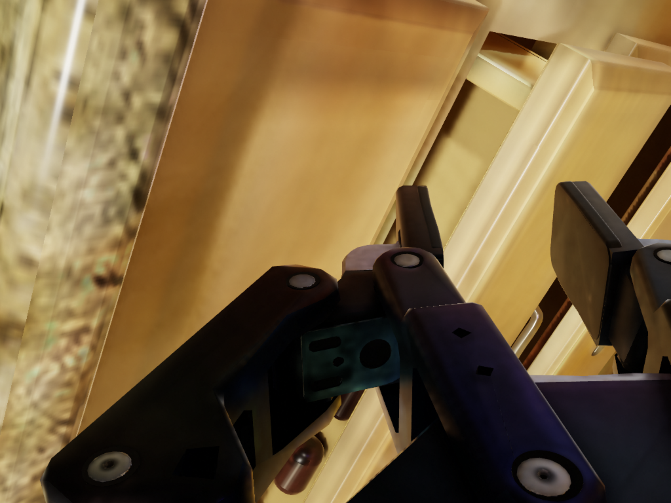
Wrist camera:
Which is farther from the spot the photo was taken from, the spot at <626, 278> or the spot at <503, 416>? The spot at <626, 278>.
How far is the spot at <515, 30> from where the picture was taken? ~13.1 inches.
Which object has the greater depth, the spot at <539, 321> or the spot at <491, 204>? The spot at <539, 321>.
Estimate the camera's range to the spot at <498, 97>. ~12.7 inches.
